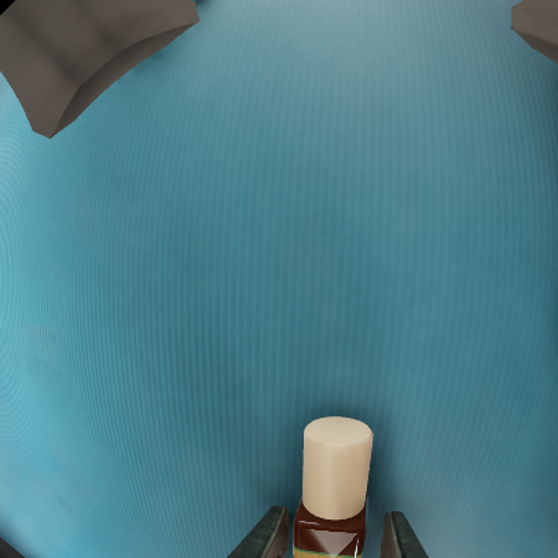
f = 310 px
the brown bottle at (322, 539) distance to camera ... 5.8 cm
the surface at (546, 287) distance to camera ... 6.4 cm
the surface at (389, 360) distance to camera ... 7.5 cm
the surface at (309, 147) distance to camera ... 8.0 cm
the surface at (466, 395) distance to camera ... 6.9 cm
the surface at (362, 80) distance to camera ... 7.7 cm
